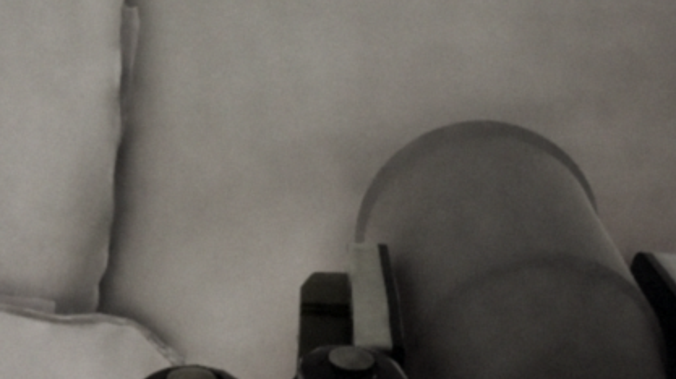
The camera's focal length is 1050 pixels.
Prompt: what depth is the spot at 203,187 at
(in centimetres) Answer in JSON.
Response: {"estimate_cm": 24.3}

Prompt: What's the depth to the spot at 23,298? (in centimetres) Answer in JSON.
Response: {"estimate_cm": 24.3}

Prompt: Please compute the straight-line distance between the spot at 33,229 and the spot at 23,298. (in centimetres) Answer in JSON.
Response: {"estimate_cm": 1.8}

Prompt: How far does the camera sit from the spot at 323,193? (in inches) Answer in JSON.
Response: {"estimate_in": 9.6}

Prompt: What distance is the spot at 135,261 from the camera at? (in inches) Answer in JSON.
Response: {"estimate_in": 9.8}

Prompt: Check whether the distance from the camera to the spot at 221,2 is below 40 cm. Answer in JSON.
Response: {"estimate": true}

